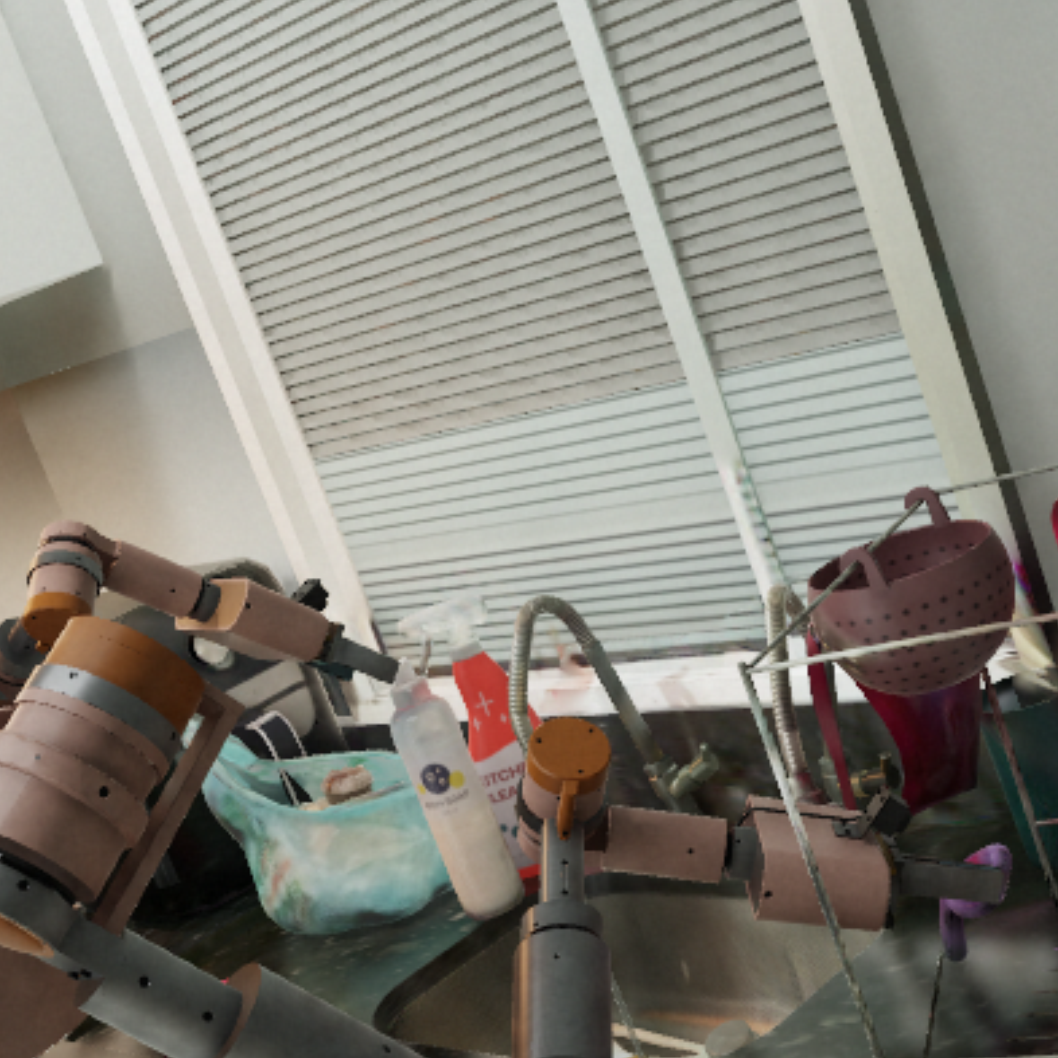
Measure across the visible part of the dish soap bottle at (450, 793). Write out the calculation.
Physical size ≈ 21.5 cm
Edge pixels: (415, 705), (500, 915)
Size in pixels = √((500 − 415)² + (915 − 705)²) = 227 px
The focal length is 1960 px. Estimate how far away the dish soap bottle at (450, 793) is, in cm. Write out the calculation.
Distance from the camera = focal length × physical size / size in pixels = 1960 × 21.5 / 227 = 185.6 cm
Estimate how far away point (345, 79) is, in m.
1.892
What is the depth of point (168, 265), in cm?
218.4
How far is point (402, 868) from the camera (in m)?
1.922
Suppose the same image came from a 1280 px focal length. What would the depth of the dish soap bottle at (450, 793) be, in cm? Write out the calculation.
Distance from the camera = focal length × physical size / size in pixels = 1280 × 21.5 / 227 = 121.2 cm
